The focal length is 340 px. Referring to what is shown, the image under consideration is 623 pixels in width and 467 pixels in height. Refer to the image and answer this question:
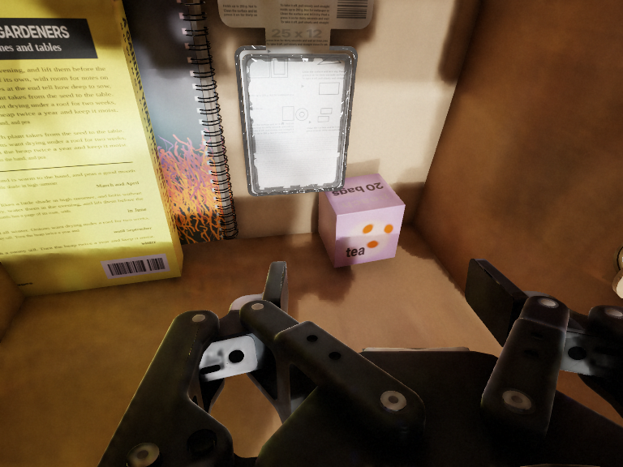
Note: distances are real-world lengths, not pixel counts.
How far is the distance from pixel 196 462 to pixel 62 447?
0.196 m

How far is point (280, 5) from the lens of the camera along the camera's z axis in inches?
8.59

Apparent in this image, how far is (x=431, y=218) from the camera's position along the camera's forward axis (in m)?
0.362

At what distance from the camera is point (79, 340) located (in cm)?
25.2

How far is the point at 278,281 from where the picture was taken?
13.7 centimetres

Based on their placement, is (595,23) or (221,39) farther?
(221,39)

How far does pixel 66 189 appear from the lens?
0.236 metres

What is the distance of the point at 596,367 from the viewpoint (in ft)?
0.359

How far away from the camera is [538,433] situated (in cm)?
6.6

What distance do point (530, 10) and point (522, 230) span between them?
5.83 inches

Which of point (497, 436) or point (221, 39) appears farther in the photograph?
point (221, 39)

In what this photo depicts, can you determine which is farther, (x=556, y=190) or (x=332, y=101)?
(x=332, y=101)

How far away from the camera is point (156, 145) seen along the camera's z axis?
0.844 feet

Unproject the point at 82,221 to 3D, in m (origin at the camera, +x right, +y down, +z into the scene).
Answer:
(-0.168, -0.009, 0.253)

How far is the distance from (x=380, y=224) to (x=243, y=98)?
0.498 feet

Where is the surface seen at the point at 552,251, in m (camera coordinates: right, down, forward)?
(0.161, 0.012, 0.230)

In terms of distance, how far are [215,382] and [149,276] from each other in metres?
0.212
